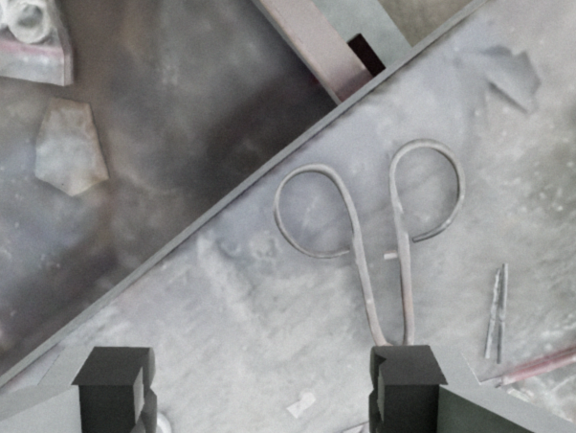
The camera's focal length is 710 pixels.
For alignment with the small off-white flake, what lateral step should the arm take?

0.9 cm to the right

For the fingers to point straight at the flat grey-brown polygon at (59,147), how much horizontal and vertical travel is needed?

11.1 cm to the left, 0.6 cm up

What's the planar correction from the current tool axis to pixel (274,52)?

0.1 cm to the left, 5.4 cm up

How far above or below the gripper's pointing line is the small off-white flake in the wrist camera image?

8.2 cm down

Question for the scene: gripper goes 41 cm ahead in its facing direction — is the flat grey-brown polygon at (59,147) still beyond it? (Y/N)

N

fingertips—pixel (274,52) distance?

Around 25.1 cm

